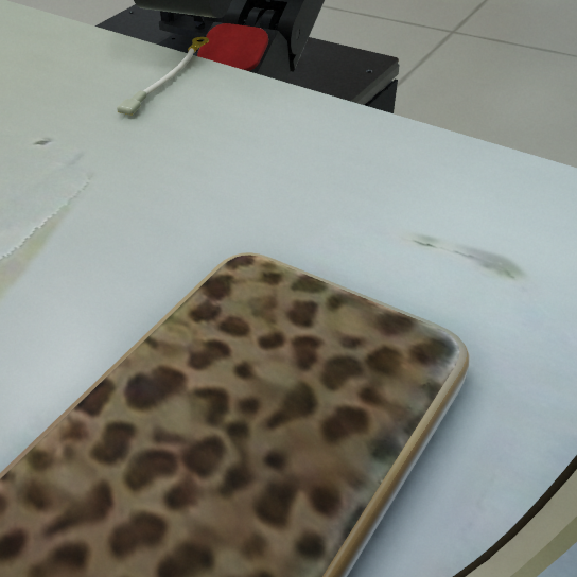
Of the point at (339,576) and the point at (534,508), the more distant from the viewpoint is the point at (339,576).
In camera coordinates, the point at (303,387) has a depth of 0.162m.
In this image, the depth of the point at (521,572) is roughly 0.092m.
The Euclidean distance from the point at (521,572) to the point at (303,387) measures 0.076m.
